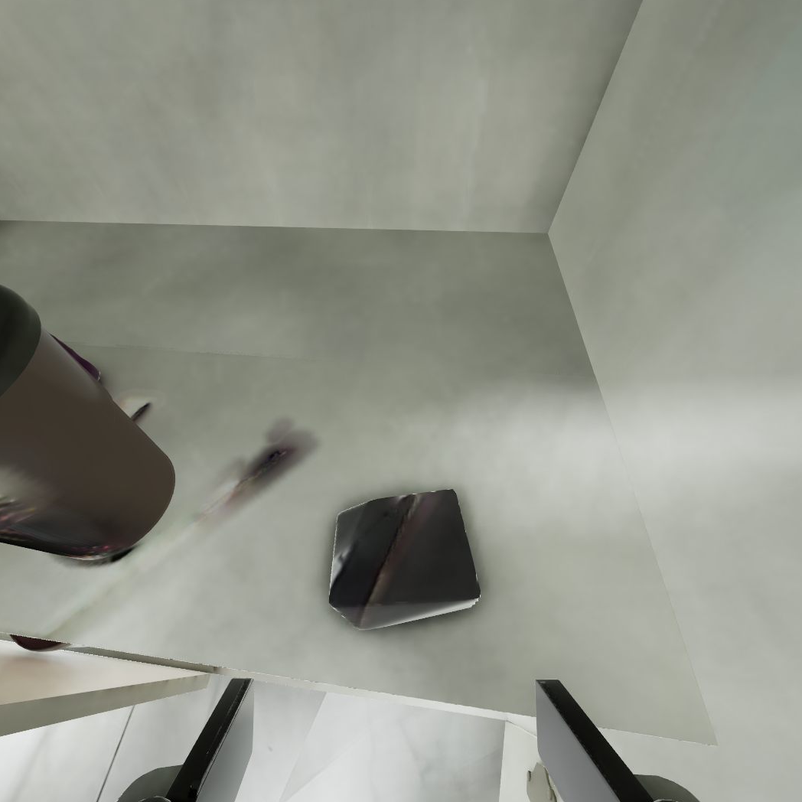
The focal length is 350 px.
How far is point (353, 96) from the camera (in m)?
0.325
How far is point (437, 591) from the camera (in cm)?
17.7
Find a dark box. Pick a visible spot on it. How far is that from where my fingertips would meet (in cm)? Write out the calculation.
Where the fingertips would meet: pixel (390, 681), depth ≈ 11.8 cm
Dark box: pixel (379, 572), depth ≈ 18.3 cm
Forward = object depth − fingertip depth = 18.3 − 11.8 = 6.5 cm
Right of the fingertips ≈ -0.1 cm
Down from the fingertips ≈ -0.5 cm
Straight-line distance = √(forward² + right² + down²) = √(6.5² + (-0.1)² + (-0.5)²) = 6.5 cm
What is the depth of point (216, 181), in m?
0.401
